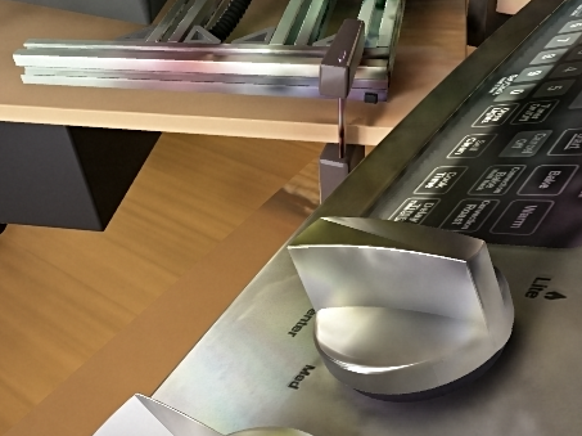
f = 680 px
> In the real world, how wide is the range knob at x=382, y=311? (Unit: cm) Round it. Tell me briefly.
Close to 5 cm.
